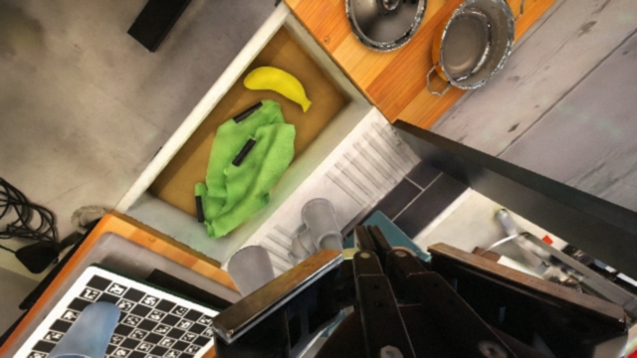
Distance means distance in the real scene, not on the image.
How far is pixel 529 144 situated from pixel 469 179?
0.060 meters

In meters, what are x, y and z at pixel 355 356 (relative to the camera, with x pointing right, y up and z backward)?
(0.010, -0.049, -0.069)

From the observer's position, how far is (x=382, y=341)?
0.220 ft

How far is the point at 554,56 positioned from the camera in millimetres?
281

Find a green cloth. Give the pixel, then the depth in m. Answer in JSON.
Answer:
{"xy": [263, 156], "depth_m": 0.381}

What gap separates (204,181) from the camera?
1.331 ft

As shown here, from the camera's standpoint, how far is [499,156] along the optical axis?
0.255m

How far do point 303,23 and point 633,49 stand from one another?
31.1 centimetres

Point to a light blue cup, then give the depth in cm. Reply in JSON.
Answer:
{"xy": [102, 316], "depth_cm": 28.7}

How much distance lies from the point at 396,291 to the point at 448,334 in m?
0.047

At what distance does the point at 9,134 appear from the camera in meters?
0.720

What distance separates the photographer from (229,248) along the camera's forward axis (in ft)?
1.366

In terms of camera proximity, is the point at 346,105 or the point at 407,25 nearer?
the point at 407,25

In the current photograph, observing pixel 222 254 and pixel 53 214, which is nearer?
pixel 222 254

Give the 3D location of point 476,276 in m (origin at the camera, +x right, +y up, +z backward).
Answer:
(0.063, -0.039, -0.101)

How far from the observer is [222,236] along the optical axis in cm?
44.0

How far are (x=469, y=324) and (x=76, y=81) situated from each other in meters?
1.014

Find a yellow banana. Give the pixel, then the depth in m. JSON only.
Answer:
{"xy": [275, 81], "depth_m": 0.345}

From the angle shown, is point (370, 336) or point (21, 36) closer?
point (370, 336)

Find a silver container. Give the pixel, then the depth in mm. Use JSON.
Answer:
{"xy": [490, 33], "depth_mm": 320}

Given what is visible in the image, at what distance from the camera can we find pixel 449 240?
1.289 meters
